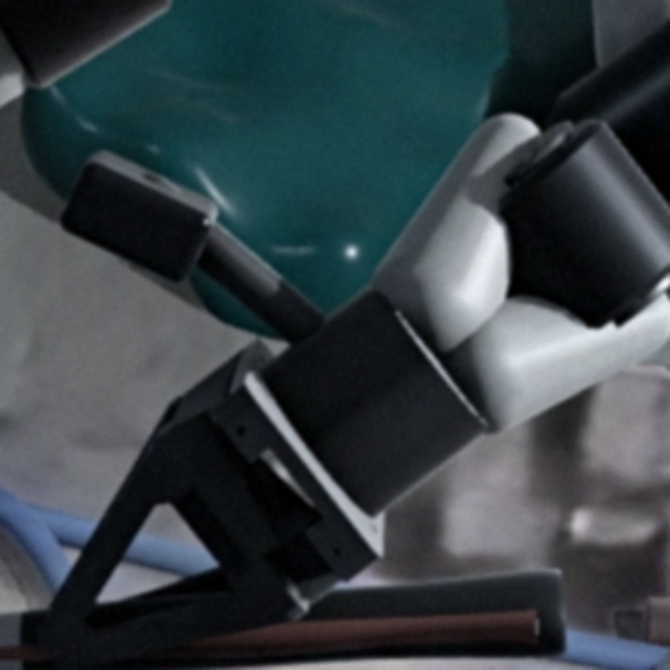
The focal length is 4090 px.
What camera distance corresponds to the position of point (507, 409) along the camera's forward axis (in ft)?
3.985

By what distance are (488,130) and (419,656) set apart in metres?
0.160

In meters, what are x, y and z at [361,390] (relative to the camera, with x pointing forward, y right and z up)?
(1.202, 0.008, -0.016)

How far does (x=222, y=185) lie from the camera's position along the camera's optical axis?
10.390ft

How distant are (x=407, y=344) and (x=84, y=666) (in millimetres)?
138

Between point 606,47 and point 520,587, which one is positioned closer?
point 520,587

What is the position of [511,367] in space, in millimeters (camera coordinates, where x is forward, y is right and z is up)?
(1211, 52, -10)

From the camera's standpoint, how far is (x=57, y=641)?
1.223 m

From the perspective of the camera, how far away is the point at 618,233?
4.018ft

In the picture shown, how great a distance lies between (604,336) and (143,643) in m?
0.166

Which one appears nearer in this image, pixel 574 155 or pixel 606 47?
pixel 574 155

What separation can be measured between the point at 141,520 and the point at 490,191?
0.144 m

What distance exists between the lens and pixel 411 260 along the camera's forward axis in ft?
3.980

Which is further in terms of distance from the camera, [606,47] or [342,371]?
[606,47]

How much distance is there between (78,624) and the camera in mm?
1220

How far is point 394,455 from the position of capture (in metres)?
1.208

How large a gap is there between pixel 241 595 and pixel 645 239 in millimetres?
162

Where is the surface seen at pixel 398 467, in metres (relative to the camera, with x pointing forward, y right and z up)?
(1.211, 0.019, -0.039)

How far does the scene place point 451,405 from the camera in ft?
3.952

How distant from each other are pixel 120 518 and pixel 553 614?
13.2 centimetres

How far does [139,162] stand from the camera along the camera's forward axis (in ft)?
10.419
